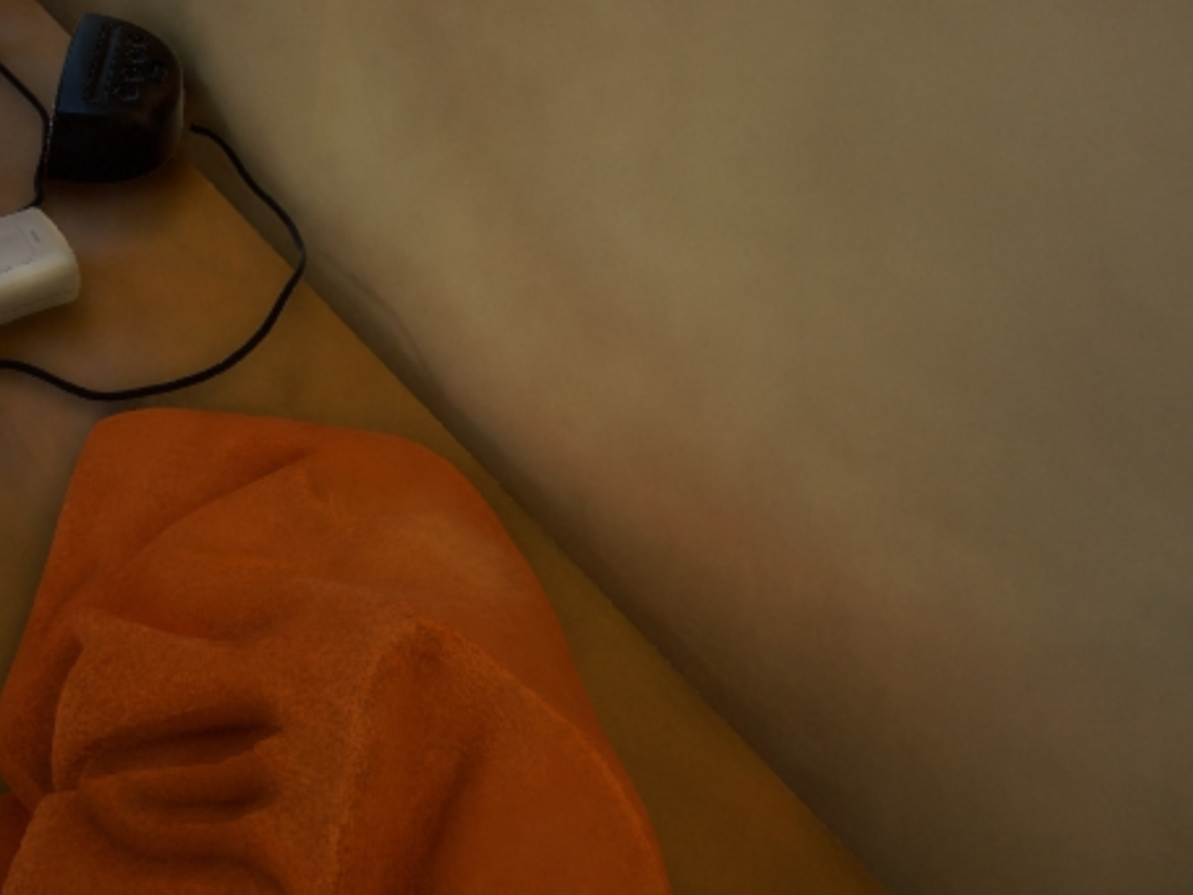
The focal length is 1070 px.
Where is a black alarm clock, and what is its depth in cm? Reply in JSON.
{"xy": [126, 95], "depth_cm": 52.2}
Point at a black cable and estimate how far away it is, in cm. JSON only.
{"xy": [278, 310], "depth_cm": 45.2}
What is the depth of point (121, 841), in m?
0.269
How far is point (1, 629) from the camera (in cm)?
38.3
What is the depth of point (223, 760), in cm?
26.5
